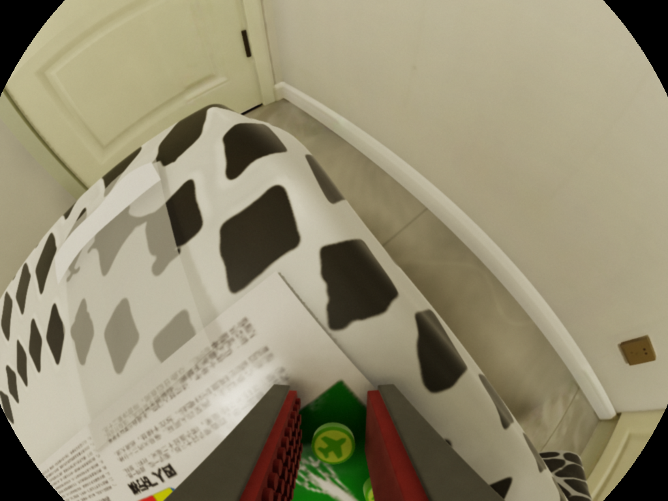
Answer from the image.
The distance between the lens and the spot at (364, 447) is 57 millimeters.
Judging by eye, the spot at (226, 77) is 742 millimeters from the camera.
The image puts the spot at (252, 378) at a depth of 68 millimeters.
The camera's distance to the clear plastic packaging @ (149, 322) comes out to 71 millimeters.
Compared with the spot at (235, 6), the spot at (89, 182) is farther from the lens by 88 millimeters.
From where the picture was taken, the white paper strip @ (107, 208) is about 89 millimeters away.
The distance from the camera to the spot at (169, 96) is 643 millimeters.
